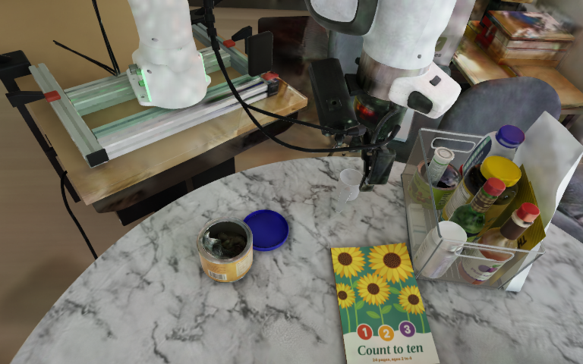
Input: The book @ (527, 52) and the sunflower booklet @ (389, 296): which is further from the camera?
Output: The book, I'd say.
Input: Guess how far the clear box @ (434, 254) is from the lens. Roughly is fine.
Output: I'd say 53 cm.
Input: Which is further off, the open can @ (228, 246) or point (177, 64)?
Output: The more distant is point (177, 64).
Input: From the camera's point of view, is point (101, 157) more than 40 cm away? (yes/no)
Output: yes
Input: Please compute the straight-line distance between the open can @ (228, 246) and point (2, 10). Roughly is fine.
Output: Just about 127 cm.
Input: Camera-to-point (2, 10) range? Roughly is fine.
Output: Looks like 119 cm.
